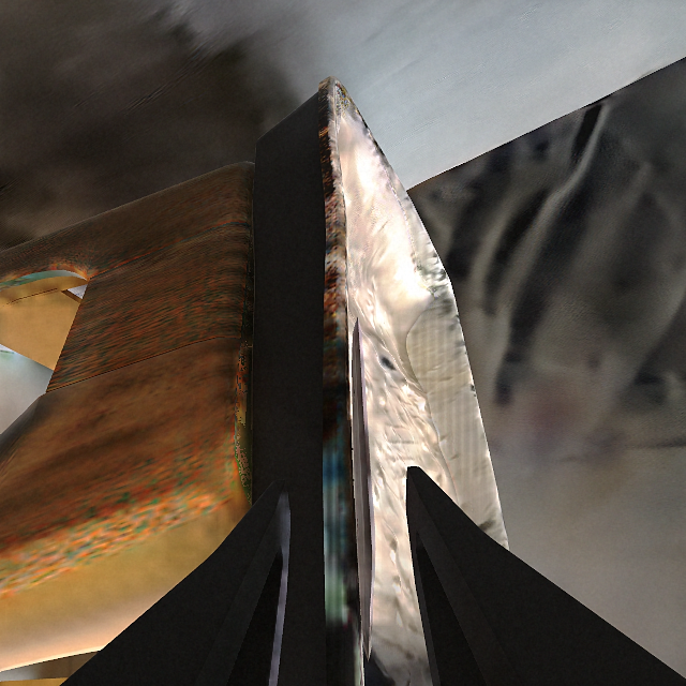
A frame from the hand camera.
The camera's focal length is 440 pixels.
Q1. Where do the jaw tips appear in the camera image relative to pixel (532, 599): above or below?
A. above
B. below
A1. A.

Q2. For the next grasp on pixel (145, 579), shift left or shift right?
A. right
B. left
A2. B.

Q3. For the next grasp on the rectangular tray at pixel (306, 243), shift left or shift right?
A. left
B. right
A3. A.

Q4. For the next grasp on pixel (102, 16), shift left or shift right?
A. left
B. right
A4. A.

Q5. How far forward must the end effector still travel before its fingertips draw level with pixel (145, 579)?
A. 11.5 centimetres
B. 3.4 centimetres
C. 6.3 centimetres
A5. B.

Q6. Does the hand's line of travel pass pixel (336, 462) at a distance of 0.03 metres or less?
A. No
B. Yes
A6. B.

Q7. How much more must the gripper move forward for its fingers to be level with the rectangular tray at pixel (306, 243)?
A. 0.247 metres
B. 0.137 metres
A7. B.

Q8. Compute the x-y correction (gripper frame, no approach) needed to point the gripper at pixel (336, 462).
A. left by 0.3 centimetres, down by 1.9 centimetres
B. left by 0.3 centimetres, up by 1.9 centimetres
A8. A.

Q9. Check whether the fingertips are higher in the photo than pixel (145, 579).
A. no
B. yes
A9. B.

